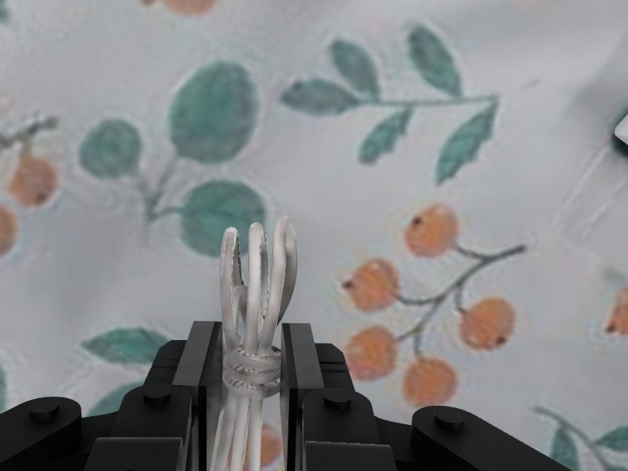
Input: Guess how far point column 149, row 374 is from the lens. Round it. Answer in a sentence.
Output: It's about 13 cm away.
Input: Report the point-to-point distance between the white bundled charging cord at column 238, row 377 and point column 138, row 247. Round it. Tell me briefly.
Output: Straight line: 9 cm.
Input: What is the distance between the camera and the white bundled charging cord at column 238, row 377? Round it. Tell me briefly.
Output: Maybe 15 cm.
Input: How far off is point column 173, row 227 from point column 149, row 374? Round it. Answer in a sentence.
Output: The distance is about 10 cm.
Input: Guess how far point column 138, row 247 is from the lens. Round it. Tell me briefly.
Output: 23 cm or so.
